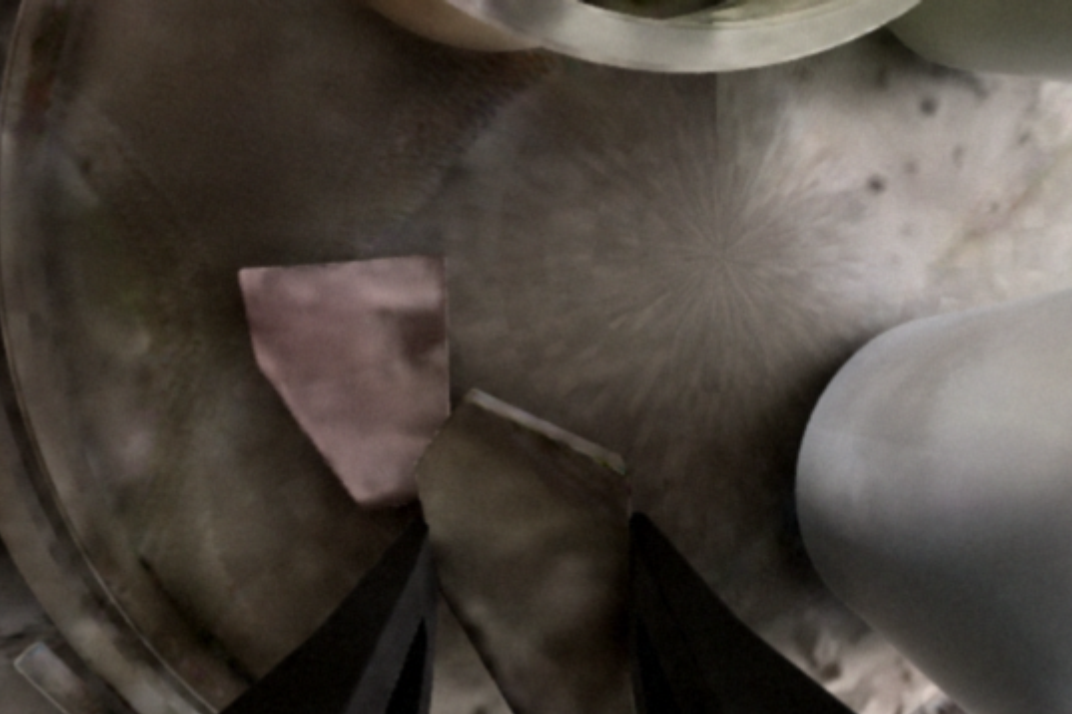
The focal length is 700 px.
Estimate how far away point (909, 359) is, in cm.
13.5
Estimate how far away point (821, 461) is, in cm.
14.7
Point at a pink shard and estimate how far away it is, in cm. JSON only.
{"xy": [360, 401], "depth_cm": 12.8}
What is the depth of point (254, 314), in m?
0.122
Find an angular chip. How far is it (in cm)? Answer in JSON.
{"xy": [492, 489], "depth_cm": 10.3}
